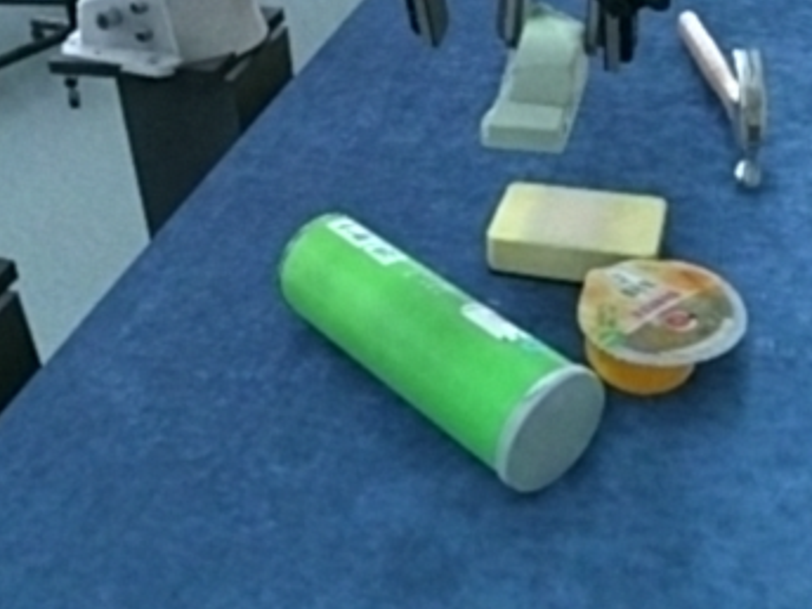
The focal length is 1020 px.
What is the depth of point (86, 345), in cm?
65.1
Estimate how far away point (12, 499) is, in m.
0.533
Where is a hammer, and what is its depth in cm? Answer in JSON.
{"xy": [751, 105], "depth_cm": 69.2}
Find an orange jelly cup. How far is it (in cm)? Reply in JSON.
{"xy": [659, 341], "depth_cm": 52.9}
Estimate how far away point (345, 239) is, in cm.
60.3
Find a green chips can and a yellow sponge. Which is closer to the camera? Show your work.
Green chips can: at (409, 317), depth ~ 53.7 cm
Yellow sponge: at (529, 213), depth ~ 67.1 cm
Compare the depths: 53.7 < 67.1
Closer to the camera: green chips can
